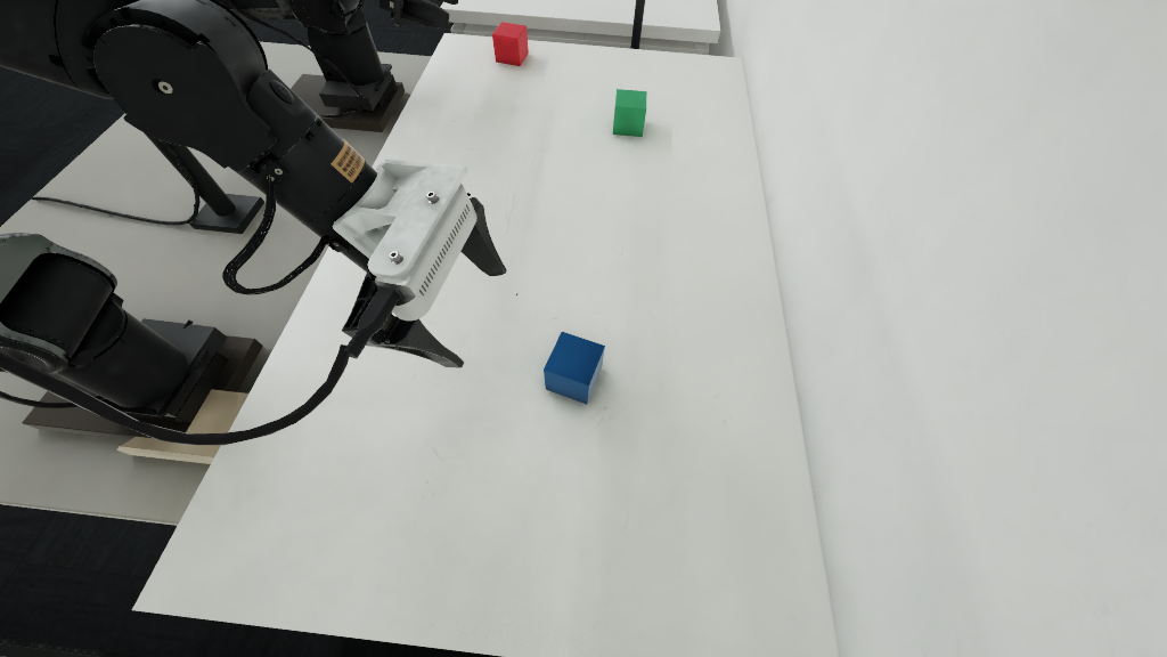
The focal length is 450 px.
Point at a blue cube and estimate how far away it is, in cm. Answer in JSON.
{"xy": [566, 364], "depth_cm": 46.3}
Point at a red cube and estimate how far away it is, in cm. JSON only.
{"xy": [516, 41], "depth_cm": 81.6}
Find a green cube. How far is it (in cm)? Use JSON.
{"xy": [635, 99], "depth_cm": 71.9}
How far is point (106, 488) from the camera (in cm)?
47.1
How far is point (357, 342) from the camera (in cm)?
22.0
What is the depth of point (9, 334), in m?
0.337
